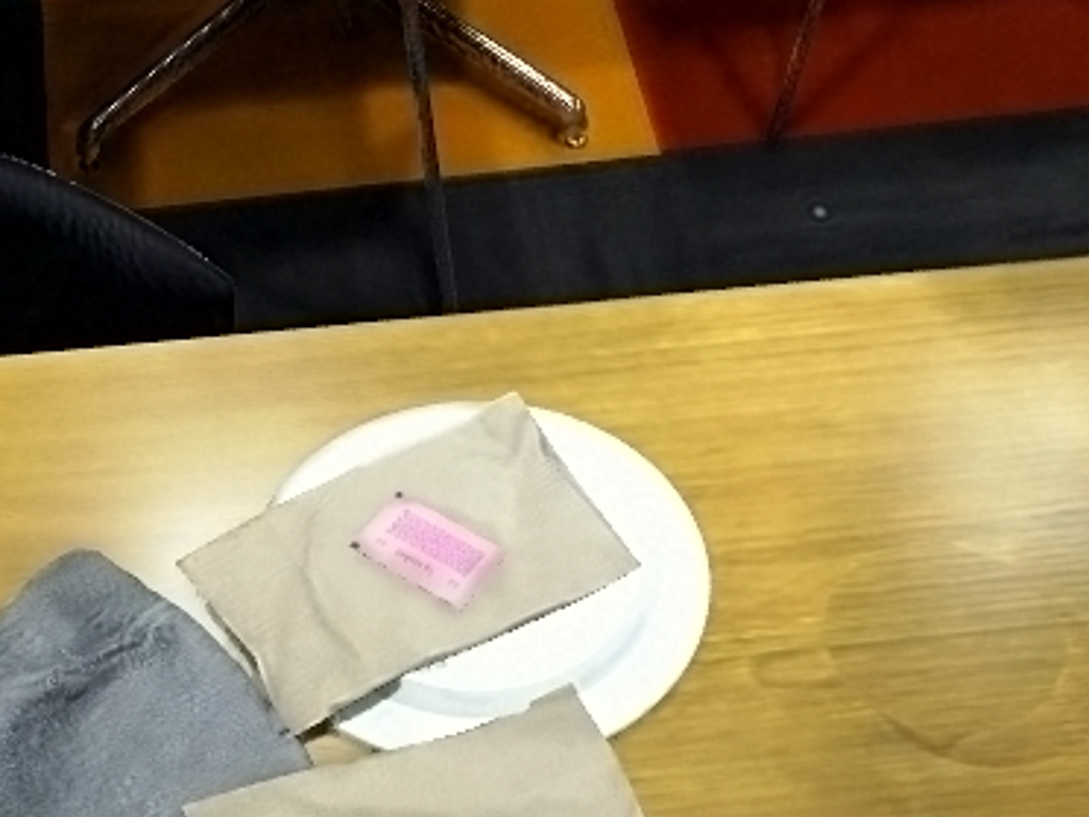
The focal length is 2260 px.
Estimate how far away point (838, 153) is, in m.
2.229
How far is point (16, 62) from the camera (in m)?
2.369
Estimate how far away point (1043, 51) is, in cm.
231.5
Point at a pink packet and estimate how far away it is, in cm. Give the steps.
Position in the image: (437, 563)
Edge pixels: (371, 518), (485, 581)
Size in pixels = sqrt((485 - 371)^2 + (581 - 518)^2) = 130 px
True size ≈ 5.5 cm
Depth = focal length * true size / size in pixels = 2260 * 5.5 / 130 = 95.6 cm
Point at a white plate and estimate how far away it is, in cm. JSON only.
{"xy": [645, 613], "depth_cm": 90.4}
